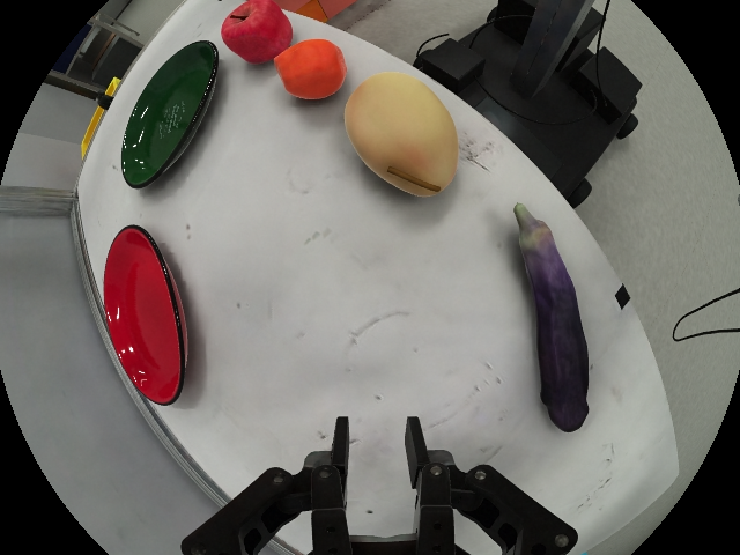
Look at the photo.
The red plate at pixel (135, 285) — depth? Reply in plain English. About 28.0 cm from the camera.
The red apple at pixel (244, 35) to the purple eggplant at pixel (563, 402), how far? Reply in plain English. Best guess: 43.4 cm.
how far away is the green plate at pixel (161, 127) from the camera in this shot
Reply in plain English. Approximately 25.1 cm.
